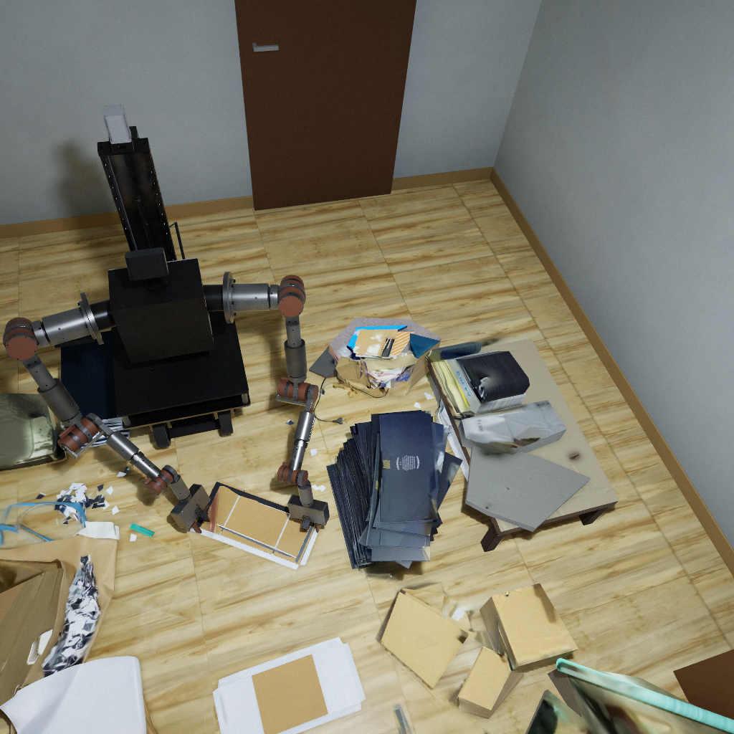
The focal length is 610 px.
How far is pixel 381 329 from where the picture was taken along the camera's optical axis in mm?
2684

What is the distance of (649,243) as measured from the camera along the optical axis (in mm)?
2502

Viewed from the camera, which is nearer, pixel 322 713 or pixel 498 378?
pixel 322 713

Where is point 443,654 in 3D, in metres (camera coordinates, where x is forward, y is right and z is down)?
(2.099, 0.263, 0.991)

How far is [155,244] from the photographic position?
2.08 metres

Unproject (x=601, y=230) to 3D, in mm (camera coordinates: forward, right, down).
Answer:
(2787, 1074, -625)

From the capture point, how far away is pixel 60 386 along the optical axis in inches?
76.51

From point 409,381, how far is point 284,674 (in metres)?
1.25

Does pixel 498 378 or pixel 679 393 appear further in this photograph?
pixel 679 393

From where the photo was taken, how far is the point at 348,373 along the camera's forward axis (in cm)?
260.4

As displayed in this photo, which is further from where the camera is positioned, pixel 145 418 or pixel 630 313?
pixel 630 313

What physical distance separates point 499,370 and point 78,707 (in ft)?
5.88

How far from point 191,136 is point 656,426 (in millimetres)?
2550

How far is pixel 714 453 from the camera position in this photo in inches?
93.28

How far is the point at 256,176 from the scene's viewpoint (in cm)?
321.9

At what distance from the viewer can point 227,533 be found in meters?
2.32

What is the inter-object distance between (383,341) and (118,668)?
153.6 centimetres

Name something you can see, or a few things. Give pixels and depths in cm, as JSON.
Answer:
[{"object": "white sheet", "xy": [282, 704], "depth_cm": 200.6}]
